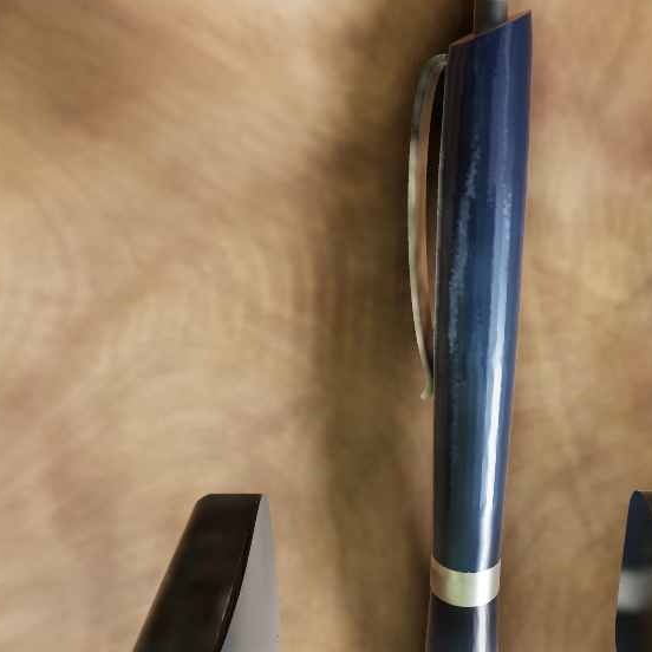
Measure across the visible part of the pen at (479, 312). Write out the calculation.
Physical size ≈ 1.5 cm
Edge pixels: (412, 309), (519, 314)
Apparent size = sqrt((519 - 412)^2 + (314 - 309)^2) = 107 px
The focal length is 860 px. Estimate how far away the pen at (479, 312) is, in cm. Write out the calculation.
Distance from the camera = focal length * physical size / apparent size = 860 * 1.5 / 107 = 12.1 cm
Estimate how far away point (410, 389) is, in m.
0.14
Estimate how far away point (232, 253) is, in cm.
12.5
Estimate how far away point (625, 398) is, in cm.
13.3
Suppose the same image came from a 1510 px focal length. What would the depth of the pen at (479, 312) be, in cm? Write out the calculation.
Distance from the camera = focal length * physical size / apparent size = 1510 * 1.5 / 107 = 21.2 cm
